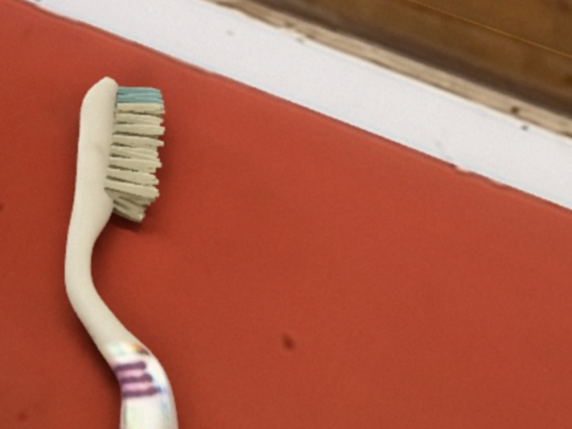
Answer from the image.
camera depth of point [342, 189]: 176 millimeters
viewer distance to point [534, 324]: 163 millimeters
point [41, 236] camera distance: 164 millimeters
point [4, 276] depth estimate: 158 millimeters
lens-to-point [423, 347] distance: 158 millimeters
